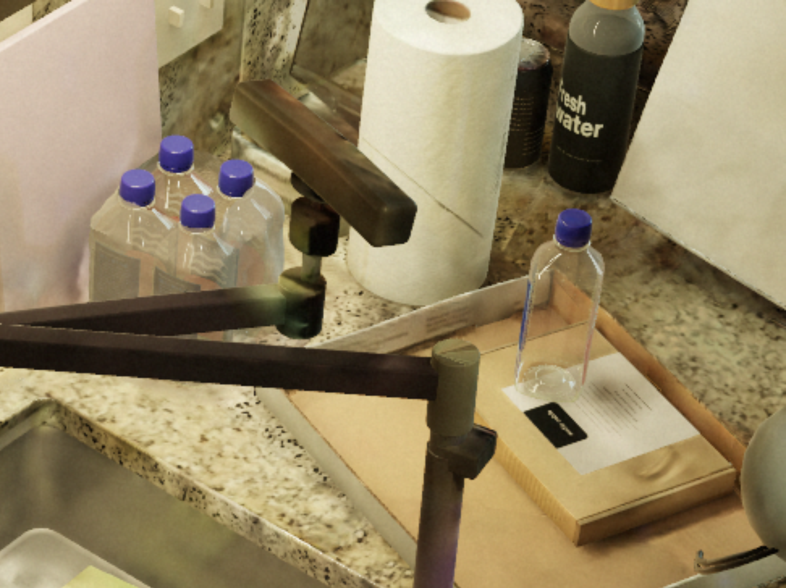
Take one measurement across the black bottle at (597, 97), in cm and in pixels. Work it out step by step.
Physical size ≈ 7.3 cm
Opposite edges: (558, 91), (633, 103)
Apparent size = √((633 − 558)² + (103 − 91)²) = 76 px
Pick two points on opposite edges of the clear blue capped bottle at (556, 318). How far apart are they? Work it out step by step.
Physical size ≈ 6.3 cm
Opposite edges: (522, 313), (595, 324)
Apparent size = √((595 − 522)² + (324 − 313)²) = 74 px
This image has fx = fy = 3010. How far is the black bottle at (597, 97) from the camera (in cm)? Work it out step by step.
Depth = focal length × physical size ÷ apparent size = 3010 × 7.3 ÷ 76 = 289.1 cm
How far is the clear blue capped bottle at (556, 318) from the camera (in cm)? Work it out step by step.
Depth = focal length × physical size ÷ apparent size = 3010 × 6.3 ÷ 74 = 256.3 cm
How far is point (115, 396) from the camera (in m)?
2.643
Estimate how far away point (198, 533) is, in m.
2.600
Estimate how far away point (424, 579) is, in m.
1.990
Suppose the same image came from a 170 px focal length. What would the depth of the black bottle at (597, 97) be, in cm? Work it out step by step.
Depth = focal length × physical size ÷ apparent size = 170 × 7.3 ÷ 76 = 16.3 cm
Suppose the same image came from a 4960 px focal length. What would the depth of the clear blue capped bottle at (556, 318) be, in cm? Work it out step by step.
Depth = focal length × physical size ÷ apparent size = 4960 × 6.3 ÷ 74 = 422.3 cm
